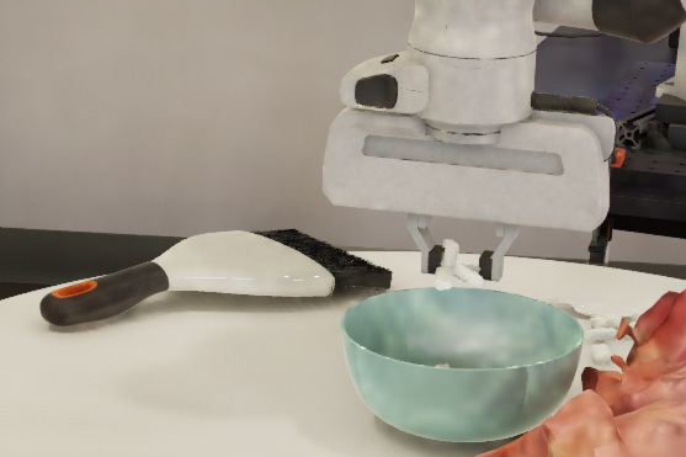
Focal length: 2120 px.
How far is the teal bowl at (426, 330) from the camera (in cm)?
145.9
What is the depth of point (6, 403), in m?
1.49
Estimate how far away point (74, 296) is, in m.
1.64
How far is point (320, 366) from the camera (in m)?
1.59
